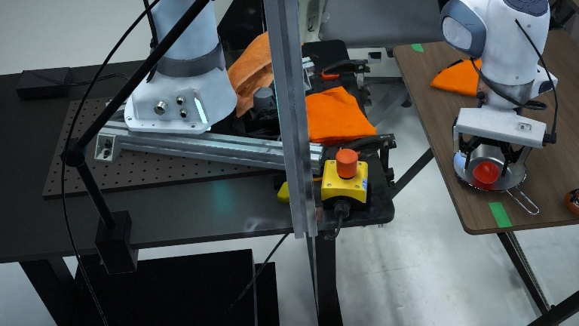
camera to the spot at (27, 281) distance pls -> 189.9 centimetres
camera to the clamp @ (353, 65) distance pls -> 128.9 centimetres
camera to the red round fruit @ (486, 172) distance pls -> 108.6 centimetres
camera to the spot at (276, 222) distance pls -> 101.6 centimetres
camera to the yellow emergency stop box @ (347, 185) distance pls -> 99.2 centimetres
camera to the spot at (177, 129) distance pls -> 110.0 centimetres
